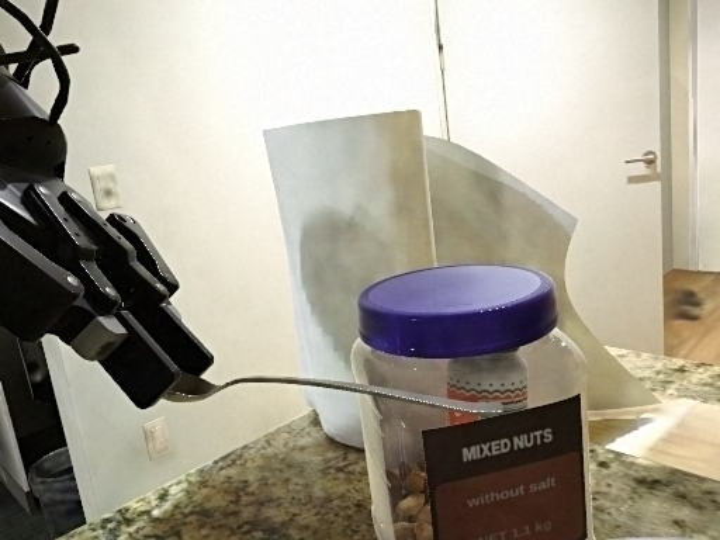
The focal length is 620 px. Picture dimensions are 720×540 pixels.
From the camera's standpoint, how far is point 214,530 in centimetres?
44.7

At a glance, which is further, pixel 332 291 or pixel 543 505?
pixel 332 291

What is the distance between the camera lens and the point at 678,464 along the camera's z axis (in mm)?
609

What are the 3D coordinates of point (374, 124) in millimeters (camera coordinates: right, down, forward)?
(11, -113, 479)

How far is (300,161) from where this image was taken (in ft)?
1.64

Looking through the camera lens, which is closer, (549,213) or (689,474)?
(689,474)

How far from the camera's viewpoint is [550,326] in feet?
1.07

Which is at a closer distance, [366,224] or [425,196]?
[366,224]

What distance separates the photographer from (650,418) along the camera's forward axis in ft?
2.31

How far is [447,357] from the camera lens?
309 mm

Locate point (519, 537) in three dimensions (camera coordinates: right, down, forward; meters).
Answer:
(0.086, 0.144, 0.332)

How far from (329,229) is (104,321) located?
0.27 meters

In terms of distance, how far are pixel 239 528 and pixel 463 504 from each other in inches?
7.87

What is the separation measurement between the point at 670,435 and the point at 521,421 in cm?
43.8

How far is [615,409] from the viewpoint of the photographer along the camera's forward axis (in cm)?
73.2

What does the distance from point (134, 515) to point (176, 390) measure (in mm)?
262

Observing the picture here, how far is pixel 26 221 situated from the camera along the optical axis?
0.25 metres

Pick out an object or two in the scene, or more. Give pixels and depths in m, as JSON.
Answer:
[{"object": "metal spoon", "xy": [194, 393], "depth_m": 0.276}]
